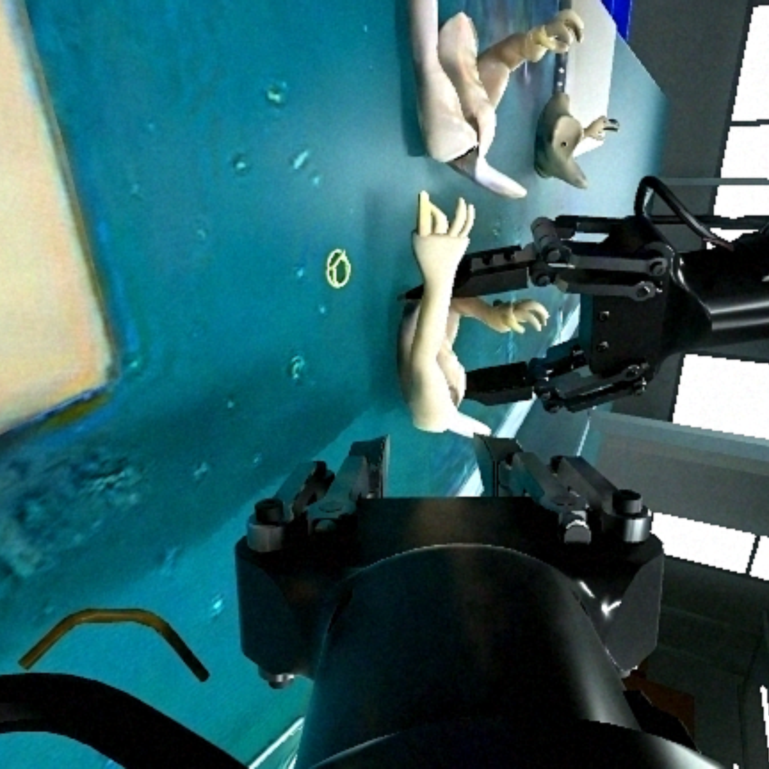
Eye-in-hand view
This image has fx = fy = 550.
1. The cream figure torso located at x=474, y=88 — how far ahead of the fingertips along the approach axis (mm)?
49 mm.
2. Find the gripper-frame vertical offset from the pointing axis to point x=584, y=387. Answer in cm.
Up: 1.1 cm.
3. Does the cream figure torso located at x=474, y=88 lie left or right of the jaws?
Right.
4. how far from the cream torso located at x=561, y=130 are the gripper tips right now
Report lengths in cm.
33.0 cm.
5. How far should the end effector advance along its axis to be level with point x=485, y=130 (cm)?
4.8 cm.
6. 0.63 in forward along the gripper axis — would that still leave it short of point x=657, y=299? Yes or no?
Yes.
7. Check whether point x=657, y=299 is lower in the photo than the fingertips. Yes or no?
No.
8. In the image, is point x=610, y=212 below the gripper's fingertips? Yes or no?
No.
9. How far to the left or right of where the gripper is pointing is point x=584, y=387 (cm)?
Right: 8.2 cm.
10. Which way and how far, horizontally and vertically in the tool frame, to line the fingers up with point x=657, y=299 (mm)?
Right: 108 mm and up: 57 mm.
